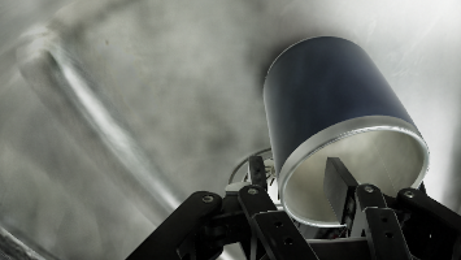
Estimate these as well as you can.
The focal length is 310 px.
1. Is pixel x=60, y=167 leftward or rightward of the gripper? Tell me briefly.
Should be left.
2. Pixel x=135, y=170: how far above or below the gripper axis, as the wrist camera sees it? Answer in a sentence.
Moving 0.044 meters down aligns it.
3. Homework: given the wrist camera view, must the robot's hand move up or down to point directly at pixel x=413, y=53? Tell me briefly.
Up from the camera's view.
4. Q: lateral offset of pixel x=135, y=170 from the end effector's fingertips. Tell me briefly.
For pixel x=135, y=170: 0.126 meters to the left.
5. How far to go forward till I'm level with pixel x=413, y=53? Tell me briefly.
Around 0.065 meters to go.
6. Relative to the gripper, how far over to the left or right is pixel x=413, y=53? Tell me briefly.
Estimate: 0.110 meters to the right.
7. How far does the arm still need to advance before the fingertips are even with pixel x=60, y=167? Tell me briefly.
0.021 meters ahead.
8. Robot, how far forward along the gripper's axis is pixel x=135, y=170 from your fingertips? Tell me briefly.
About 0.093 meters.
